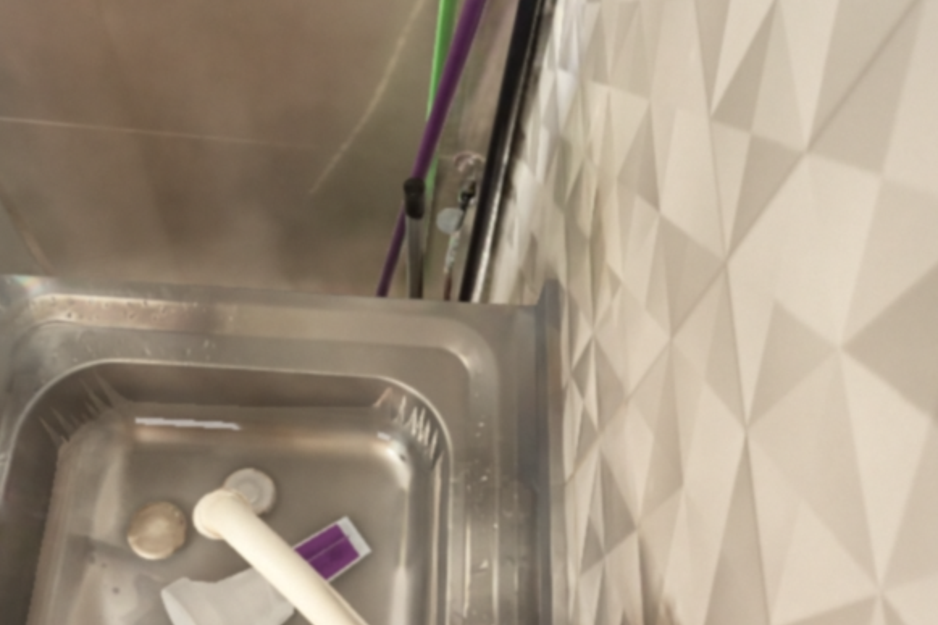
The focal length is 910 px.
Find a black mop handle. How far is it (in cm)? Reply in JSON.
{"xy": [523, 33], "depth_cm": 89.4}
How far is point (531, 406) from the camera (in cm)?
85.0
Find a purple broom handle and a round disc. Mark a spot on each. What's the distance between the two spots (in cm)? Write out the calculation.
Purple broom handle: at (423, 162), depth ≈ 113.3 cm
Round disc: at (160, 530), depth ≈ 89.4 cm
Difference in the image plane ≈ 49.0 cm
Depth difference = 113.3 − 89.4 = 23.9 cm
Distance = √(difference in the image plane² + depth difference²) = √(49.0² + 23.9²) = 54.5 cm
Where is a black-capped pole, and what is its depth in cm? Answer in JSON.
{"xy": [415, 212], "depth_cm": 97.0}
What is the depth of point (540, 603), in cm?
77.7
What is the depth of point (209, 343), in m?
0.860
